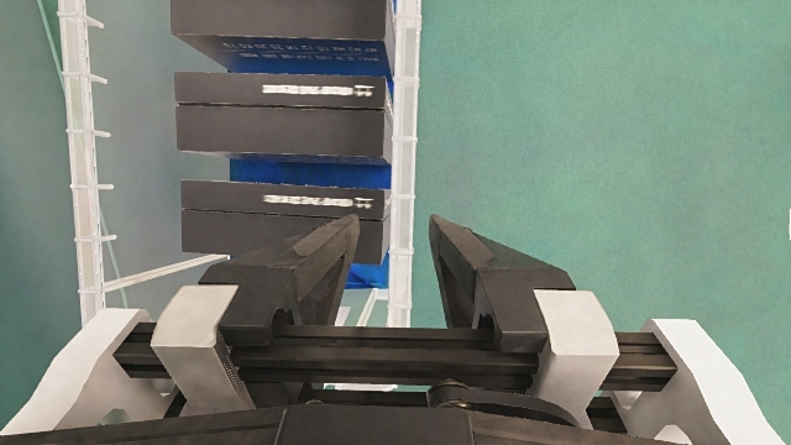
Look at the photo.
hey which is nearer the gripper tips, the spot at (26, 140) or the black box located at (339, 145)? Tell me briefly.
Answer: The black box located at (339, 145) is the closer one.
Is the spot at (485, 165) beyond where the jaws end up after a 4.4 inches advance along their pointing direction? Reply YES or NO.
Answer: YES
How far must you still advance to be level with the spot at (754, 115)? Use inches. Tell me briefly.
Answer: 8 inches.
